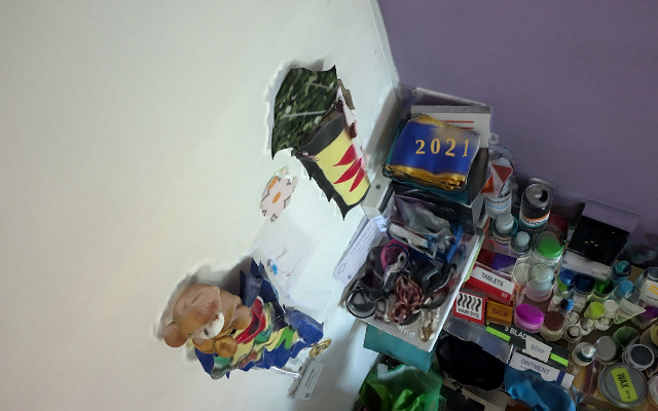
The depth at the brown toy animal seen at (214, 320) is 61.6 centimeters.
A straight line from the brown toy animal seen at (214, 320) to the crumpled blue sheet seen at (557, 396) would be 84.3 centimeters long.
The camera's distance to the spot at pixel (573, 338) is greater than its distance to the spot at pixel (474, 188) by 18.5 centimeters.
Seen from the camera, the spot at pixel (227, 293) lies at a depth of 66.6 centimeters.
The crumpled blue sheet seen at (557, 396) is at a depth of 110.9 centimeters.
The black drink can seen at (535, 213) lies at roughly 104.9 centimeters from the camera.
The depth of the spot at pixel (358, 236) is 108.1 centimeters.
Measured from the camera, the spot at pixel (510, 236) is 116.8 centimeters away.
